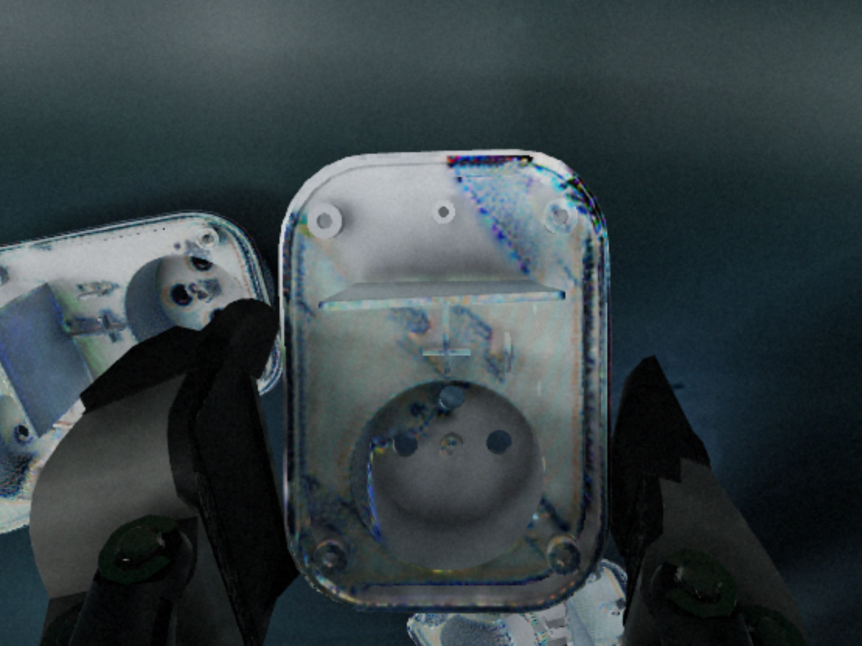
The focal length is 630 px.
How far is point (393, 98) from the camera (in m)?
0.166
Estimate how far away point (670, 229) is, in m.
0.181
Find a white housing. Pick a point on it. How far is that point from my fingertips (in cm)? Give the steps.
Where the fingertips would meet: at (450, 381), depth: about 13.1 cm
White housing: at (385, 522), depth: about 12.0 cm
Forward = object depth - fingertip depth = 12.0 - 13.1 = -1.1 cm
Right of the fingertips: about -1.2 cm
Down from the fingertips: about 2.5 cm
Straight-line distance = sqrt(forward^2 + right^2 + down^2) = sqrt((-1.1)^2 + (-1.2)^2 + 2.5^2) = 3.0 cm
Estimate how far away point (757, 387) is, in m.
0.205
